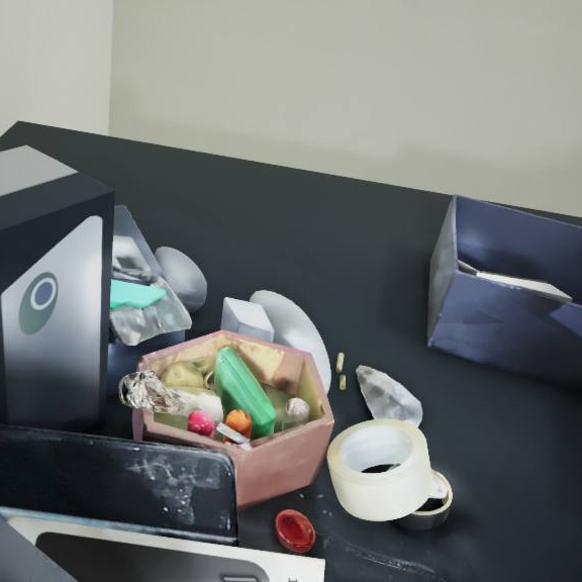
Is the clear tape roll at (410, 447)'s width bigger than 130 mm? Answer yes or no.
no

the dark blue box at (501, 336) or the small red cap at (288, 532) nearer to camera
small red cap

